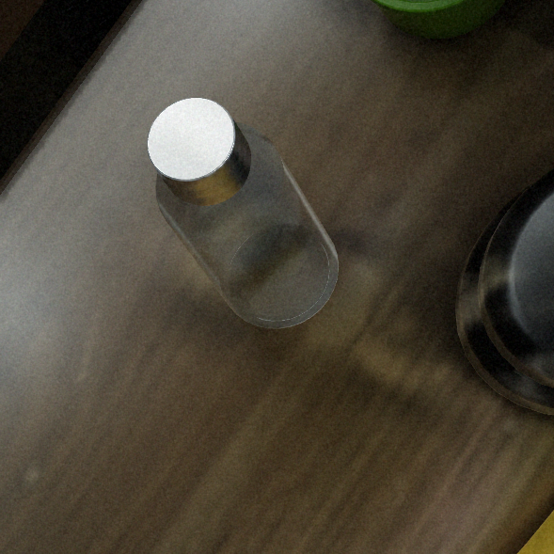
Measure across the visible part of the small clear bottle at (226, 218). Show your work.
Physical size: about 3.3 cm
Opposite edges: (183, 245), (294, 178)
Size in the image = sqrt((294 - 183)^2 + (245 - 178)^2) = 130 px
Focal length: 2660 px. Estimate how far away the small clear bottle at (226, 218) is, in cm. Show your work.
Distance from the camera = focal length * physical size / size in the image = 2660 * 3.3 / 130 = 67.5 cm
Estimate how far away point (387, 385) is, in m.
0.728
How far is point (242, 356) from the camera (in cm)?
73.9
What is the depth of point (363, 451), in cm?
72.2
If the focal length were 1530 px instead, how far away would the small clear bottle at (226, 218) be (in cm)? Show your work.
Distance from the camera = focal length * physical size / size in the image = 1530 * 3.3 / 130 = 38.8 cm
